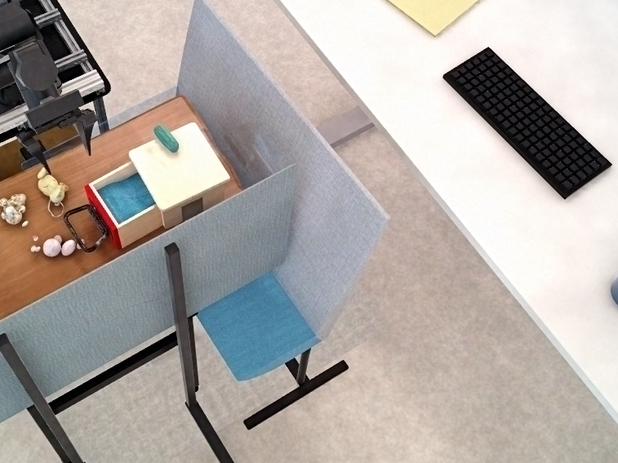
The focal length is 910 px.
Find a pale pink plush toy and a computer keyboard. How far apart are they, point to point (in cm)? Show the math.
Pale pink plush toy: at (50, 250), depth ≈ 175.3 cm
Computer keyboard: at (495, 86), depth ≈ 189.5 cm
Difference in the image plane ≈ 95.2 cm
Depth difference = 189.5 − 175.3 = 14.2 cm
Distance = √(difference in the image plane² + depth difference²) = √(95.2² + 14.2²) = 96.3 cm
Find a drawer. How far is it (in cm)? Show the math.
Location: (138, 228)
Edge pixels: (92, 182), (128, 244)
Size in pixels = √((128 − 92)² + (244 − 182)²) = 72 px
Actual size ≈ 14.0 cm
Depth = focal length × actual size ÷ size in pixels = 910 × 14.0 ÷ 72 = 176.9 cm
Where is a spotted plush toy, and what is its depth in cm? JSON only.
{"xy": [13, 204], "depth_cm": 179.2}
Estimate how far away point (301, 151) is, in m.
1.72
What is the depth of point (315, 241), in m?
1.80
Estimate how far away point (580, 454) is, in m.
2.27
